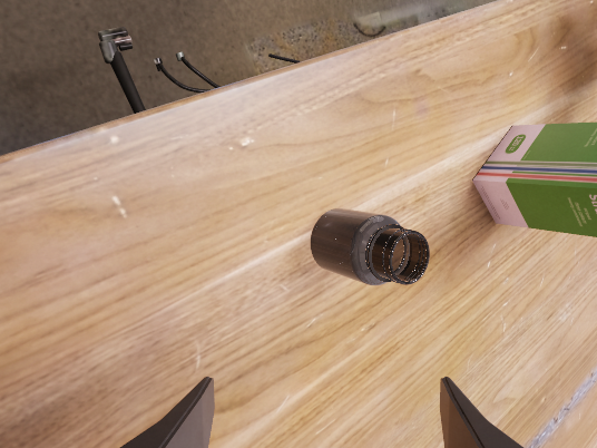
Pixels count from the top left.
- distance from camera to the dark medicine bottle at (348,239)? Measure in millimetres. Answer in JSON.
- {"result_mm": 310}
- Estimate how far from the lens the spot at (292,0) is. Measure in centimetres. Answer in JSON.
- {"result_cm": 128.5}
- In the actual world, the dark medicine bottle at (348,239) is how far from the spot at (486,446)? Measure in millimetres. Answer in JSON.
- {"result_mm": 197}
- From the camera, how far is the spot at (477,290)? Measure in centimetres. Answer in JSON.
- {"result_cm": 45.5}
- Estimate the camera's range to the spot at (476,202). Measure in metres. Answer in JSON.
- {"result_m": 0.440}
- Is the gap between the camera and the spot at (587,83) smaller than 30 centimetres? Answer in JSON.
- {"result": false}
